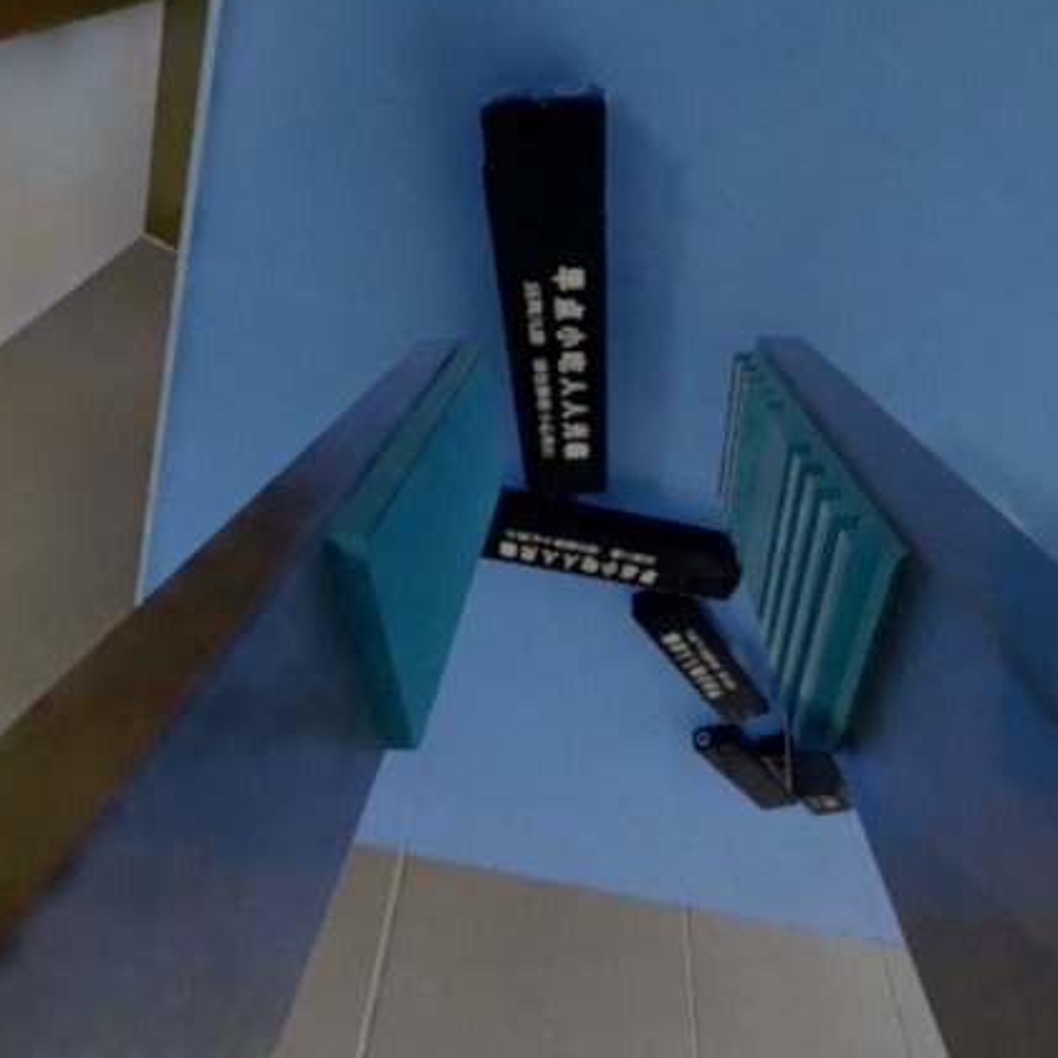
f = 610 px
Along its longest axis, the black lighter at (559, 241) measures 7.7 centimeters.
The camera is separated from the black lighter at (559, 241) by 10.1 centimeters.
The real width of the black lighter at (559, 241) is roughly 2.0 centimeters.
